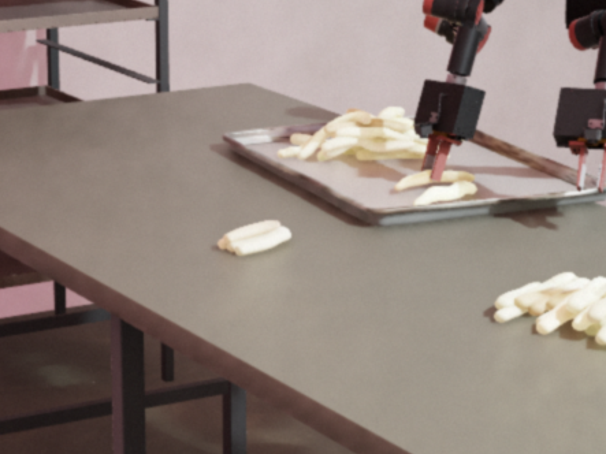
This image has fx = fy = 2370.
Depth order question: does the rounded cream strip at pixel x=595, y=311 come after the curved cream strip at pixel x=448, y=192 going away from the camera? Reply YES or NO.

NO

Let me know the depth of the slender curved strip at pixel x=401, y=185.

Around 4.11 m.

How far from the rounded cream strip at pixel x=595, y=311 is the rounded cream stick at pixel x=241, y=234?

Looks like 0.70 m.

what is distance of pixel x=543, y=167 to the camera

Pixel x=543, y=167 sits about 4.28 m away.

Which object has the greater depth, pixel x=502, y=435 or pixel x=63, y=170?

It would be pixel x=63, y=170.

